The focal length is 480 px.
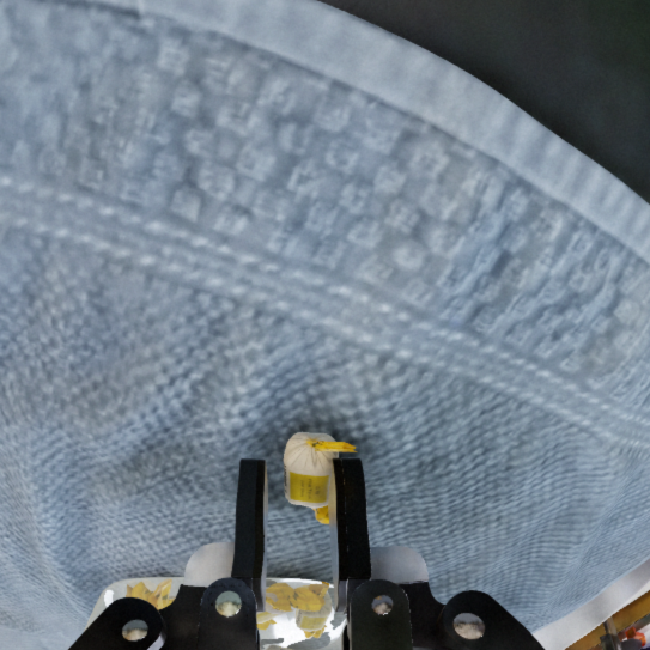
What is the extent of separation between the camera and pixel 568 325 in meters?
0.118

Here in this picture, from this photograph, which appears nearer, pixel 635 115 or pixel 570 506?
pixel 635 115

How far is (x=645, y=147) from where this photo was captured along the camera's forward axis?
9.6 cm

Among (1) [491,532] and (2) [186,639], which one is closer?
(2) [186,639]

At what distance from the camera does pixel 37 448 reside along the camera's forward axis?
13.1cm

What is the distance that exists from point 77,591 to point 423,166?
0.234 m

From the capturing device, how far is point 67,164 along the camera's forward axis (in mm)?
91

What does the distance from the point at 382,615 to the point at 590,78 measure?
124mm

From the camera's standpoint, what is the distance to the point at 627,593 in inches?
9.89

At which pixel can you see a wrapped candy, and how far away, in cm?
[316, 474], 12.2 cm

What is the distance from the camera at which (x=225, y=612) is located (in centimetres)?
8.2

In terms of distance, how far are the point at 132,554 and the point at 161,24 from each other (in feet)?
0.630

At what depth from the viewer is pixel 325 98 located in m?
0.087

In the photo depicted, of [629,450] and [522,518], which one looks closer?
[629,450]

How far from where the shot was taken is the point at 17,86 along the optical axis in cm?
7.9

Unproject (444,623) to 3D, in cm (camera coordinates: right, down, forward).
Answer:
(2.6, 5.9, 8.2)

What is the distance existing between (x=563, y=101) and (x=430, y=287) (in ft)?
0.177

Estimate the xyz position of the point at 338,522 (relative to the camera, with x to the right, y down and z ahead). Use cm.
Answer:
(0.4, 4.6, 10.5)
